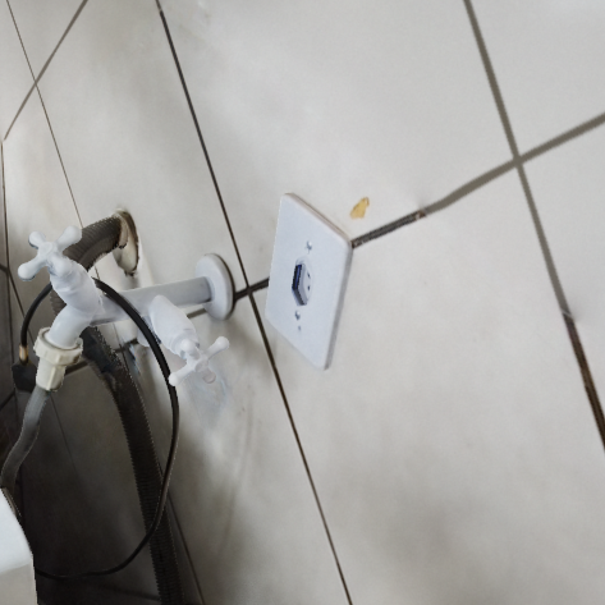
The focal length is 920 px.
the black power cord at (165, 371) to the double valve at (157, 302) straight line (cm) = 5.7
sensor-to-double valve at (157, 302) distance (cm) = 74.1
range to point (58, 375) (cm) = 73.3
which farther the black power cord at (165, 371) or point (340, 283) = black power cord at (165, 371)
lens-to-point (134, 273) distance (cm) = 92.0
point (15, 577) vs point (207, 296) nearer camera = point (15, 577)
